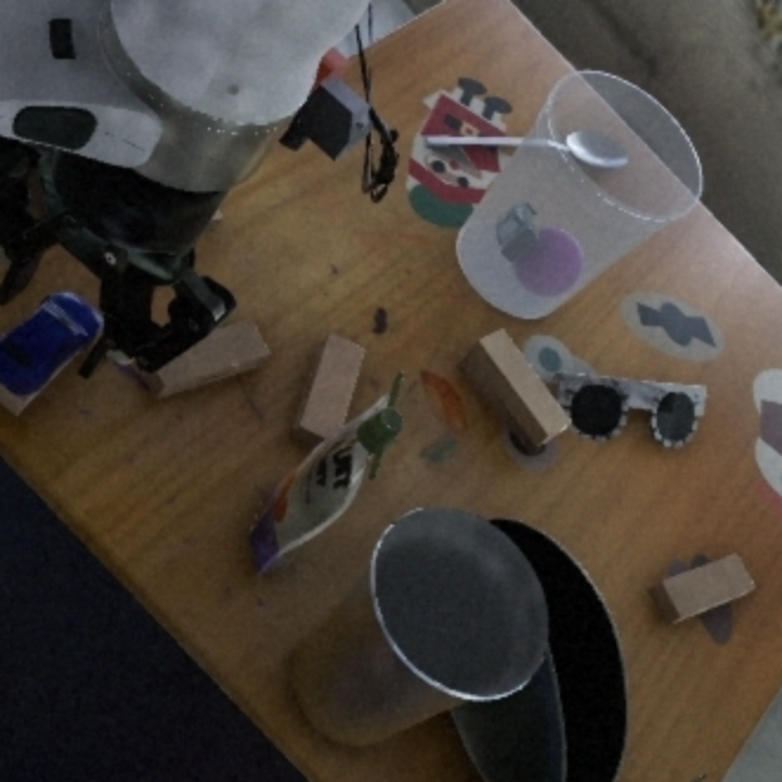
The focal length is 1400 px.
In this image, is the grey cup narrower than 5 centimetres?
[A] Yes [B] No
B
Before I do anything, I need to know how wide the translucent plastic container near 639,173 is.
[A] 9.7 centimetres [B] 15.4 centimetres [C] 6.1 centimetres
A
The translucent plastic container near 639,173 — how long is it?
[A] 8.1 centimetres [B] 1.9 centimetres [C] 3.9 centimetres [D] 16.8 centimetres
D
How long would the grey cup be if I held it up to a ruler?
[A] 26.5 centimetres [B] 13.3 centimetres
B
